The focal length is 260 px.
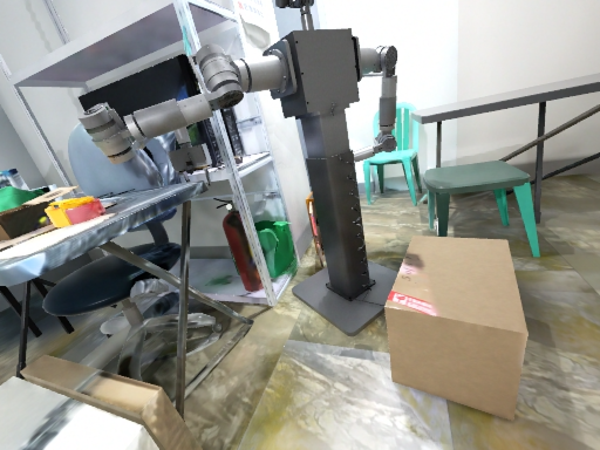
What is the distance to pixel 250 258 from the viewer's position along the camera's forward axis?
143.9 cm

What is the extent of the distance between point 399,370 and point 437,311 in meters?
0.288

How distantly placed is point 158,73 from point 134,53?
1.277 ft

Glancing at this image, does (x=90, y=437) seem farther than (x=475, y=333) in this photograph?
No

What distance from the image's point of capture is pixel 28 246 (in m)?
0.619

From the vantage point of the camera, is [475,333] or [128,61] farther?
[128,61]

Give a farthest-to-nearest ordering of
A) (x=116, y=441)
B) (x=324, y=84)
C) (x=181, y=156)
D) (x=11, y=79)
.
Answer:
(x=11, y=79), (x=181, y=156), (x=324, y=84), (x=116, y=441)

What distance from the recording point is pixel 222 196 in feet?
5.762

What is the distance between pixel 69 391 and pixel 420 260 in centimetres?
114.2

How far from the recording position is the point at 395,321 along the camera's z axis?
2.617 feet

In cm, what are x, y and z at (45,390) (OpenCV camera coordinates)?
(-69.9, 45.5, 72.5)

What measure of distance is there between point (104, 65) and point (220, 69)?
47.69 inches

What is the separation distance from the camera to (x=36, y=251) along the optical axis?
57.0cm

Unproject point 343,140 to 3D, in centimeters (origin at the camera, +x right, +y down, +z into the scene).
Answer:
(18.3, -35.3, 109.7)

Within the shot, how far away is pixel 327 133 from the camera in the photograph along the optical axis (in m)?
1.042

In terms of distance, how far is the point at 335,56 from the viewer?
38.35 inches

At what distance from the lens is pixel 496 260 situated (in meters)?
0.888
